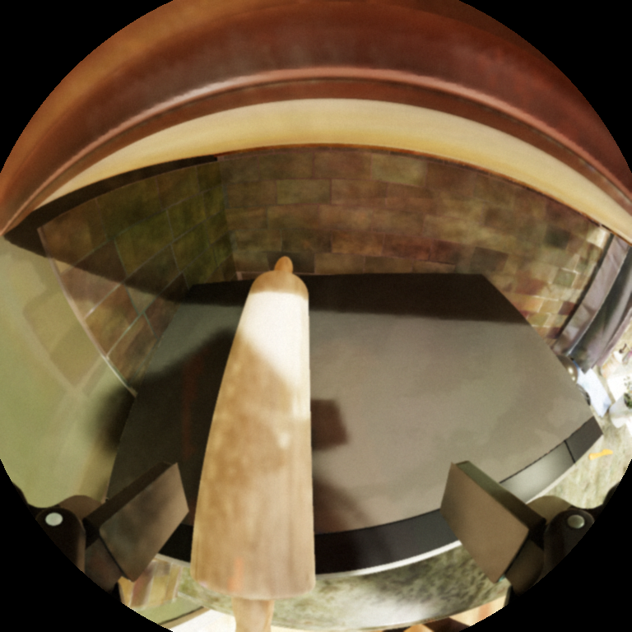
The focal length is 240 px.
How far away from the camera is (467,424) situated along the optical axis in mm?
161

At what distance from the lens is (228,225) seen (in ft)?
1.445

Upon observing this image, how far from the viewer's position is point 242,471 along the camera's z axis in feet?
0.296

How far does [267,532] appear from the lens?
0.070 meters

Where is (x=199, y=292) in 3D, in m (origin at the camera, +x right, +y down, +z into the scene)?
(-0.172, -0.035, 0.324)

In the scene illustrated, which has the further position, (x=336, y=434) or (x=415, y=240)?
(x=415, y=240)

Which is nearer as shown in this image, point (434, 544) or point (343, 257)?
point (434, 544)

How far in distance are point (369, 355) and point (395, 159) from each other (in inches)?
12.99

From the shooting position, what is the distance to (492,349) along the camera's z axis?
8.90 inches

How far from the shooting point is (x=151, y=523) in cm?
3.5

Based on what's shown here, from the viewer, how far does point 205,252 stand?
1.221 feet

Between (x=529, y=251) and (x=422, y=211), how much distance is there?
29.2 centimetres

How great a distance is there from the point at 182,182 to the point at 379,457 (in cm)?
40.3

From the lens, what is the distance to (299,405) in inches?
5.29

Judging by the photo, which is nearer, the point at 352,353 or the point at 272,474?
the point at 272,474

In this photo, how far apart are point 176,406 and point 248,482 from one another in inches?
5.27

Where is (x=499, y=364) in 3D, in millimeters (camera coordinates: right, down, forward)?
(203, 54, 207)
